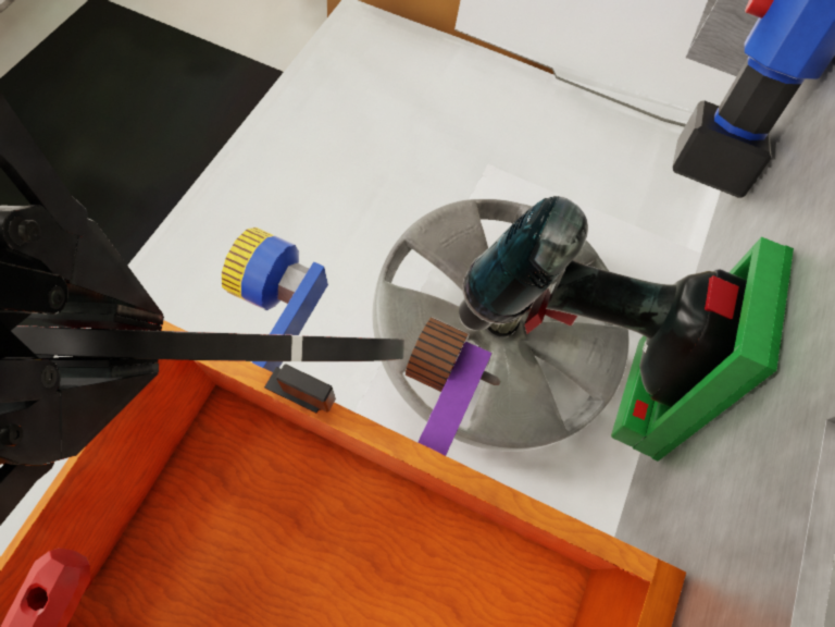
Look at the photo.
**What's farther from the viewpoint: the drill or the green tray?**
the green tray

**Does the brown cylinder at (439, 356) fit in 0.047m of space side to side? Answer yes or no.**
yes

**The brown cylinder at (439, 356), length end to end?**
0.040m

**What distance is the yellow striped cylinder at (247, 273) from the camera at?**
0.392m

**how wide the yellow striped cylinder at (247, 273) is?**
0.048m

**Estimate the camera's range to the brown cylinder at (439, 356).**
0.376m

